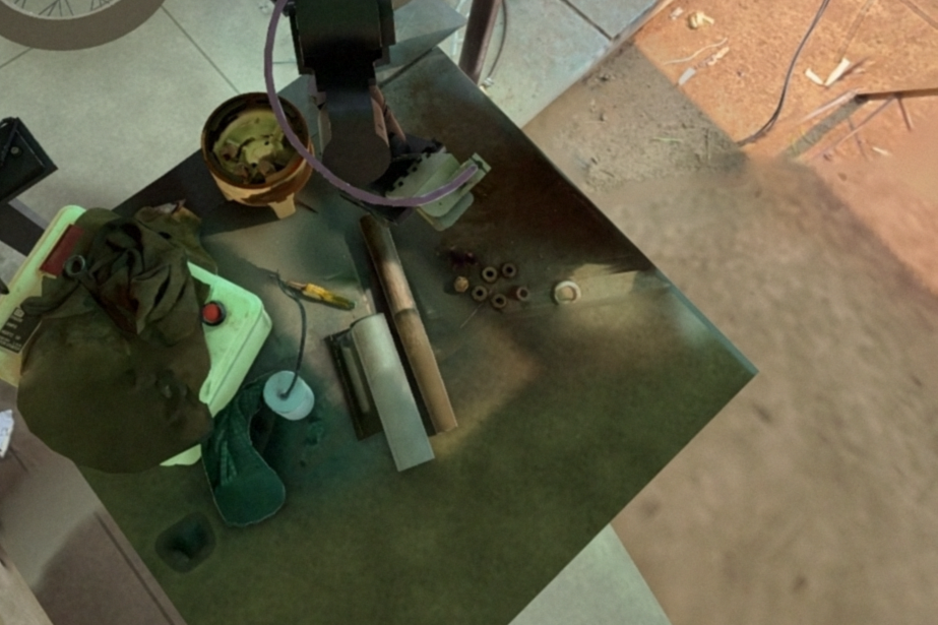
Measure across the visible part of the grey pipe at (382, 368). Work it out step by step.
Actual size ≈ 18.9 cm
Endpoints: (364, 317), (416, 464)
Size in pixels = sqrt((416 - 364)^2 + (464 - 317)^2) = 156 px
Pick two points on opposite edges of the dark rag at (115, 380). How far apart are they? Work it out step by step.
Actual size ≈ 29.2 cm
Endpoints: (114, 473), (119, 215)
Size in pixels = sqrt((119 - 114)^2 + (473 - 215)^2) = 258 px
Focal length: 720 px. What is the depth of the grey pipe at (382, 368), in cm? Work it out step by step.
Distance = focal length * actual size / size in pixels = 720 * 18.9 / 156 = 87.2 cm
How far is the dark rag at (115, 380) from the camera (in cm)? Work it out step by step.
Distance = focal length * actual size / size in pixels = 720 * 29.2 / 258 = 81.5 cm
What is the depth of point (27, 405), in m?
0.80
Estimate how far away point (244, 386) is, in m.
0.90
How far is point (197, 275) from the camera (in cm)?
86.1
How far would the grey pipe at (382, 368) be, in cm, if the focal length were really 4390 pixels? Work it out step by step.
Distance = focal length * actual size / size in pixels = 4390 * 18.9 / 156 = 531.9 cm
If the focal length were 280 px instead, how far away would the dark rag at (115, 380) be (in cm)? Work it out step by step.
Distance = focal length * actual size / size in pixels = 280 * 29.2 / 258 = 31.7 cm
